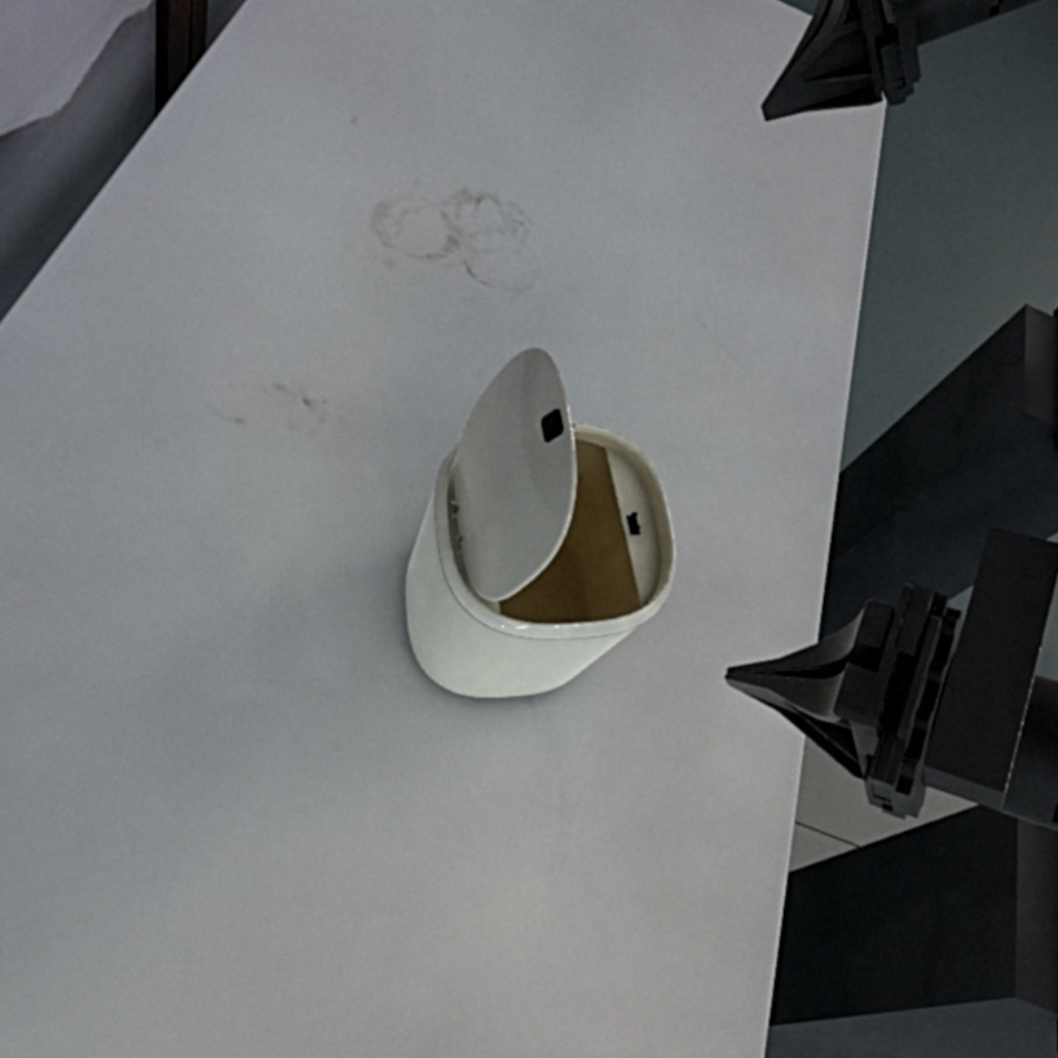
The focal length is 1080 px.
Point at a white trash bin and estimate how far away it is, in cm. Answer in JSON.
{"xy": [576, 577], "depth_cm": 75.1}
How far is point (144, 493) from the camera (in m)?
0.697
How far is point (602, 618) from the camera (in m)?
0.711
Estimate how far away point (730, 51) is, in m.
1.131
